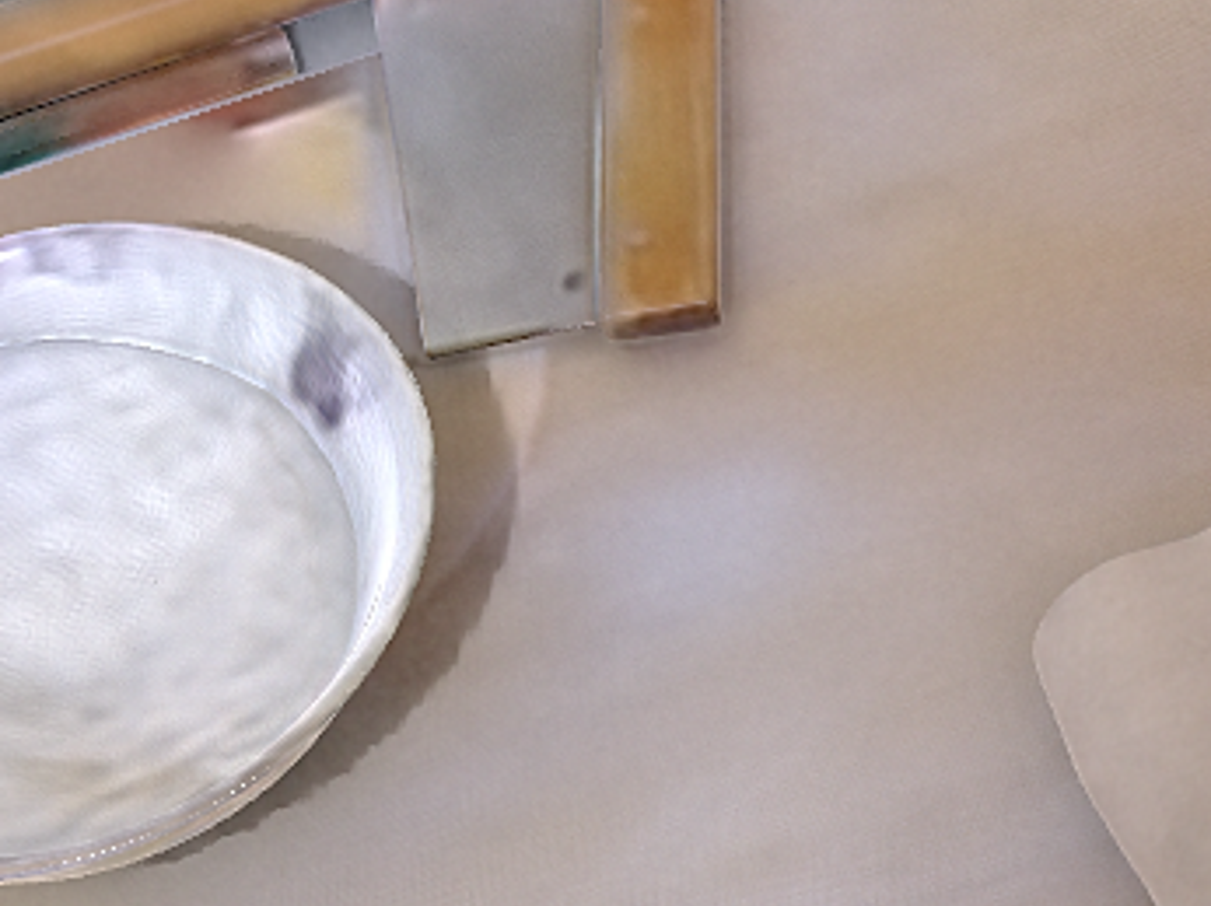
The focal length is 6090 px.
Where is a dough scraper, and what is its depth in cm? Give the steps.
Pixel: (537, 138)
Endpoints: (399, 172), (720, 126)
Apparent size = √((720 - 399)² + (172 - 126)²) = 324 px
Actual size ≈ 10.2 cm
Distance from the camera = focal length · actual size / apparent size = 6090 · 10.2 / 324 = 191.7 cm
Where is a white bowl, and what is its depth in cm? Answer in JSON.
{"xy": [180, 267], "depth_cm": 174.9}
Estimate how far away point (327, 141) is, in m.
1.870
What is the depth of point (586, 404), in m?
1.792
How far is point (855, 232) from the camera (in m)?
1.821
